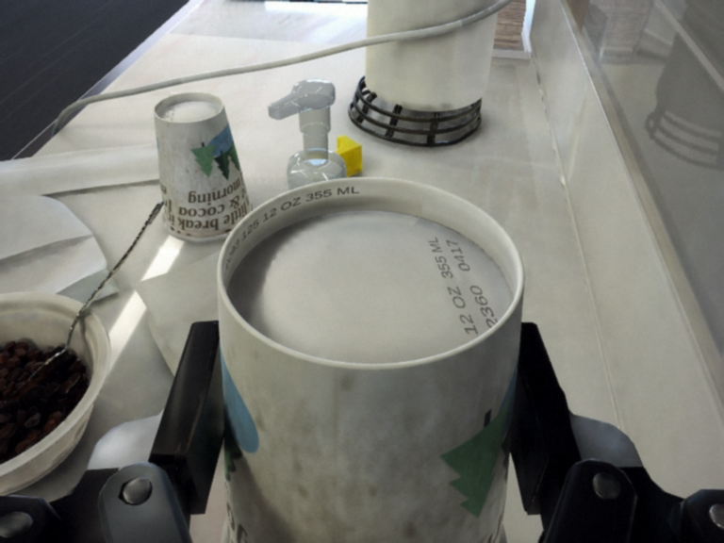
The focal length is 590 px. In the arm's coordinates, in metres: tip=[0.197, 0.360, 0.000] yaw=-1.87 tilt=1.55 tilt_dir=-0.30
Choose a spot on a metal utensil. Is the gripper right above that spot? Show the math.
Metal utensil: at (43, 369)
Spot straight below the gripper: (360, 504)
Offset right in the image ≈ -0.200 m
Offset up in the image ≈ 0.139 m
Image right, in the arm's axes = (cos(yaw), sin(yaw)) = (cos(-1.87), sin(-1.87)) = (-0.295, -0.956)
Image up, in the arm's axes = (-sin(yaw), cos(yaw)) = (0.956, -0.295)
Move = offset right × image right + offset up × image up = -0.200 × (-0.295, -0.956) + 0.139 × (0.956, -0.295) = (0.192, 0.150) m
Target = tip + move = (0.197, 0.360) + (0.192, 0.150) = (0.389, 0.510) m
Distance to move = √(0.192² + 0.150²) = 0.244 m
Lined up (within 0.02 m)? 0.244 ≥ 0.02, so no
